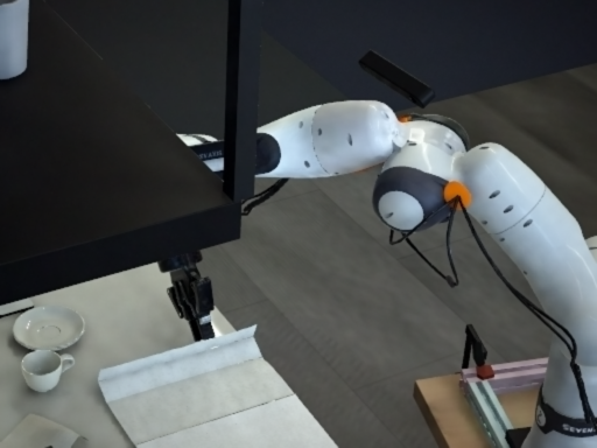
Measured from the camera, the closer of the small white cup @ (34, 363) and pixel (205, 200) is pixel (205, 200).
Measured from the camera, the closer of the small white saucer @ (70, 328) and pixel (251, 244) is the small white saucer @ (70, 328).
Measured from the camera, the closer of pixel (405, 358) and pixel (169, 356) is pixel (169, 356).
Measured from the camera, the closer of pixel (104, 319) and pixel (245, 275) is pixel (104, 319).
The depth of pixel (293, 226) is 4.0 m.
